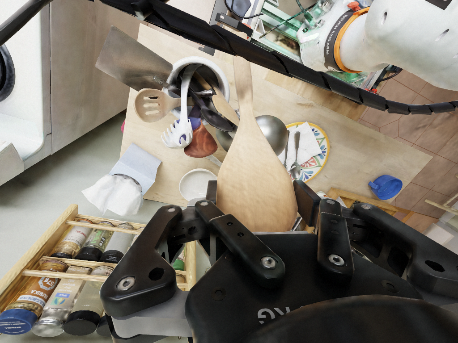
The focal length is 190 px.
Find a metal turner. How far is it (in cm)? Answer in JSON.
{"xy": [146, 64], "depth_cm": 36.0}
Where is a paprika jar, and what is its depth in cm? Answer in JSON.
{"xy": [14, 321], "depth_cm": 29.8}
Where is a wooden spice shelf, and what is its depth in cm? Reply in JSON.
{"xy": [56, 230], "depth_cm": 41.6}
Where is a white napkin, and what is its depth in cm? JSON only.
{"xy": [306, 140], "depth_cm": 69.5}
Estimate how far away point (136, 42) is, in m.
0.333
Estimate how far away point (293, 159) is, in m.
0.728
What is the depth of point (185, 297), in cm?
7.0
